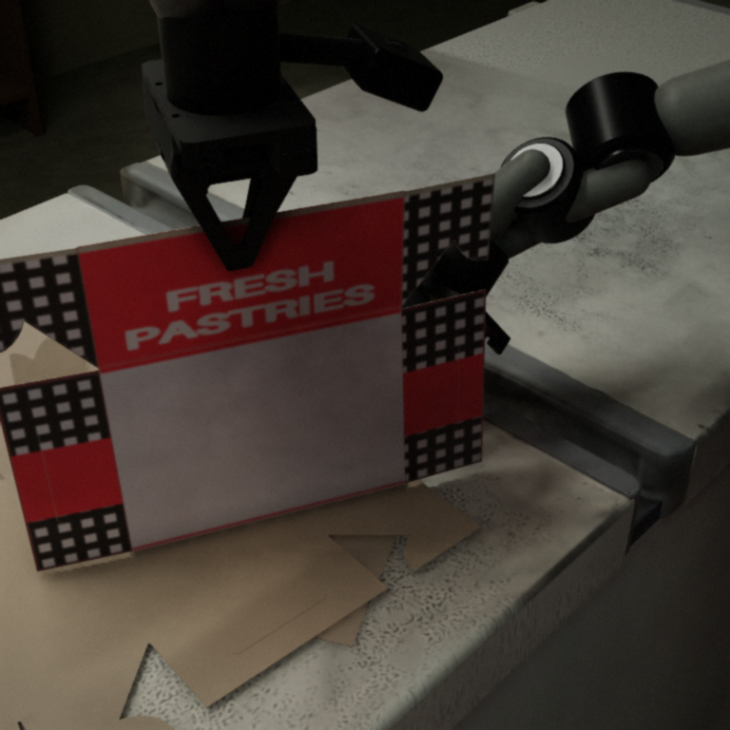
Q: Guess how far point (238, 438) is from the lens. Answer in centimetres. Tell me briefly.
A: About 67.4 centimetres from the camera.
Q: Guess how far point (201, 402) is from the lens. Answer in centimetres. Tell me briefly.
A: About 65.3 centimetres from the camera.
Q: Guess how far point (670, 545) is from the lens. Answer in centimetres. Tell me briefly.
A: About 87.2 centimetres from the camera.
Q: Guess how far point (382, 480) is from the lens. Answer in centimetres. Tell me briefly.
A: About 72.9 centimetres from the camera.
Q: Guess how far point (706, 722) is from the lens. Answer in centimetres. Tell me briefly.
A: About 126.1 centimetres from the camera.
